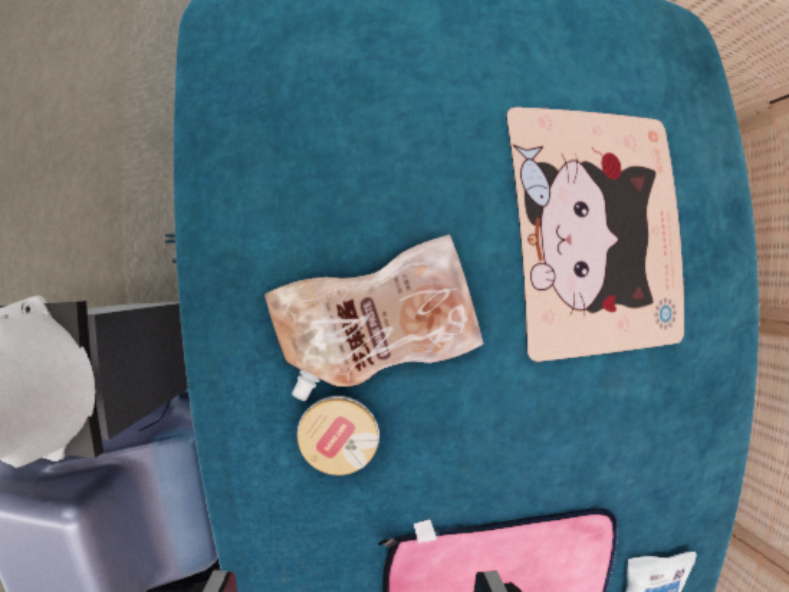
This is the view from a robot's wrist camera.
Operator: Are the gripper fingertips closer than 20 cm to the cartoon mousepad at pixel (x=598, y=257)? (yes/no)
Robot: No.
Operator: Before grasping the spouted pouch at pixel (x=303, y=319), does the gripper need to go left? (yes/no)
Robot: Yes.
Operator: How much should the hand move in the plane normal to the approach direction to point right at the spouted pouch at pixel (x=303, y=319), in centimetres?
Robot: It's 4.6 cm left and 7.8 cm up in the gripper's frame.
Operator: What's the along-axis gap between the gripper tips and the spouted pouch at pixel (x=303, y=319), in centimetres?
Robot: Still 26.5 cm.
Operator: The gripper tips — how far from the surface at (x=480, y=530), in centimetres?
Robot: About 34.7 cm straight-line.
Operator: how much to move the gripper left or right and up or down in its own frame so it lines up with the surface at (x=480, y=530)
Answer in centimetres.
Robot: The in-plane displacement from the gripper axis to the surface at (x=480, y=530) amounts to 13.3 cm right and 15.0 cm down.
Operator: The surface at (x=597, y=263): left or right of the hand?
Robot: The surface at (x=597, y=263)? right.
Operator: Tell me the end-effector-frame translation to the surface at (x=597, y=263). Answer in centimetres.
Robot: In the gripper's own frame, the offset from the fingertips to the surface at (x=597, y=263) is 24.7 cm right, 13.3 cm up and 28.4 cm forward.
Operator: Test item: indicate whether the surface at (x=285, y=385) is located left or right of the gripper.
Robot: It's left for the surface at (x=285, y=385).
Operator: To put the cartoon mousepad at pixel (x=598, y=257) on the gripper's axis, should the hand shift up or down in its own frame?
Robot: The gripper should go up.
